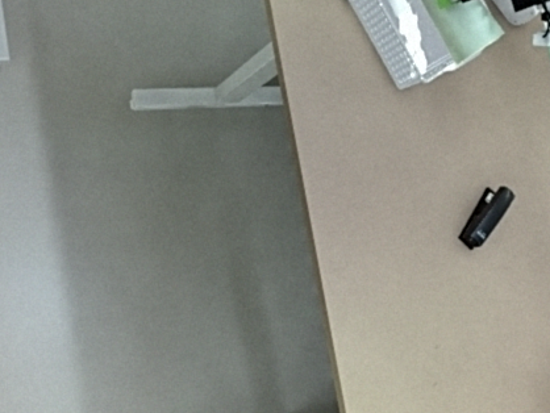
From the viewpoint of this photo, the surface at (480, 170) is 4.5 ft away.
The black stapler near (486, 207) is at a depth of 4.4 ft.
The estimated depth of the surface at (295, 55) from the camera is 4.1 ft.
